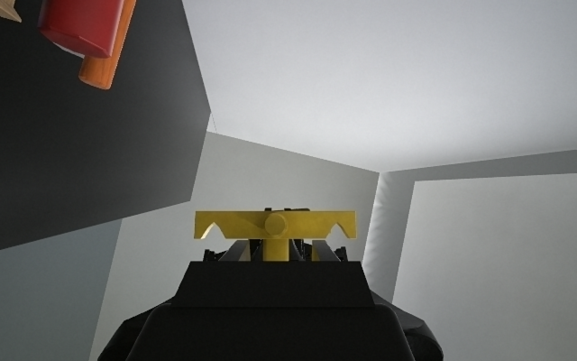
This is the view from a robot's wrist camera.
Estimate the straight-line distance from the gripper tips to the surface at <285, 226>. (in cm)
1.5
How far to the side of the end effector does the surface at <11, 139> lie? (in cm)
left: 36.7
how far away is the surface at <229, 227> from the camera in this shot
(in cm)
16.2
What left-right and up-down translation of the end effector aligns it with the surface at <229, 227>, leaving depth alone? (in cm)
left: 3.0, up: 0.2
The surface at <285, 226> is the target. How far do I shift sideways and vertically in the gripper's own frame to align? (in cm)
right: 0.2, up: 1.4
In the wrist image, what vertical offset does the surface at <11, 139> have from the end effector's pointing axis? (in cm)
up: 0.5
